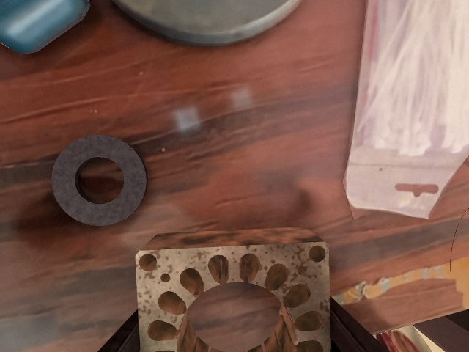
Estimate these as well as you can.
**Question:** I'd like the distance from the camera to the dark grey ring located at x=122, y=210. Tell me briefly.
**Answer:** The depth of the dark grey ring is 11.3 centimeters.

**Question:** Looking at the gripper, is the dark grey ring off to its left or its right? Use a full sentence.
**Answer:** Horizontally, the dark grey ring is offset from the gripper to the left.

